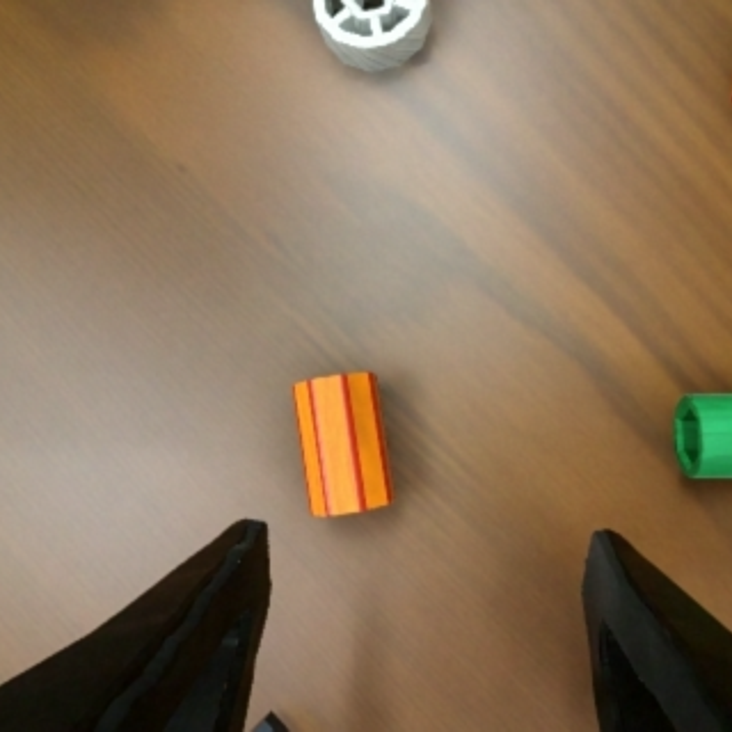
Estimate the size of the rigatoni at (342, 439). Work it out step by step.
Actual size ≈ 3.4 cm
Edge pixels: (334, 375), (353, 512)
Apparent size = √((353 - 334)² + (512 - 375)²) = 138 px
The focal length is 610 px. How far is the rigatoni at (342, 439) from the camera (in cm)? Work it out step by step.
Distance = focal length × actual size / apparent size = 610 × 3.4 / 138 = 15.0 cm
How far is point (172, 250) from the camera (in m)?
0.18
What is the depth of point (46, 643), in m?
0.17
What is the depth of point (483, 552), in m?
0.17
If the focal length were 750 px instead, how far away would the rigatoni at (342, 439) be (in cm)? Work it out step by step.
Distance = focal length × actual size / apparent size = 750 × 3.4 / 138 = 18.5 cm
